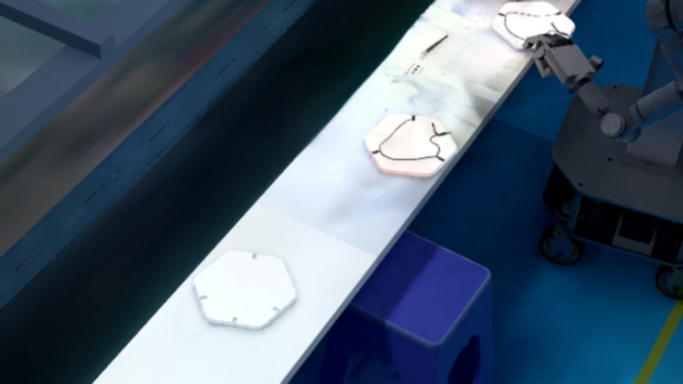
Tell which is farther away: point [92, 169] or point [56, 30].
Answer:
Point [92, 169]
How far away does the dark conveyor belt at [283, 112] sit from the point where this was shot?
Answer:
3.36 m
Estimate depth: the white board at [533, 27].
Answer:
3.62 m
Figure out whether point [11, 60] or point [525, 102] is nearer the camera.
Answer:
Point [11, 60]
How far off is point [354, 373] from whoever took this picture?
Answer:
3.66 m
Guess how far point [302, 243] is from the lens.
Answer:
3.03 m
